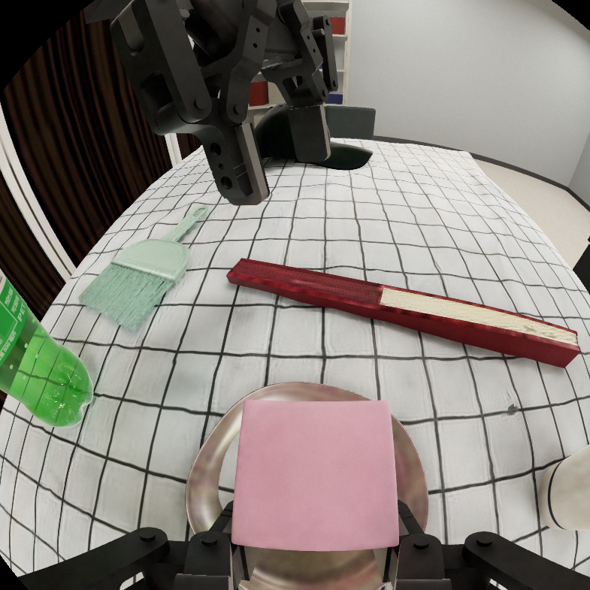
Question: depth of pixel (86, 506)
[A] 51 millimetres
[B] 109 millimetres
[C] 24 millimetres
Answer: [B]

Question: In this picture, how far from the camera is the green brush at (162, 267)?
[A] 517 millimetres
[B] 259 millimetres
Answer: [B]

Question: need distance pixel (328, 265) to the pink cube at (323, 453)
[A] 121 millimetres
[B] 197 millimetres
[C] 74 millimetres
[D] 322 millimetres
Answer: [B]

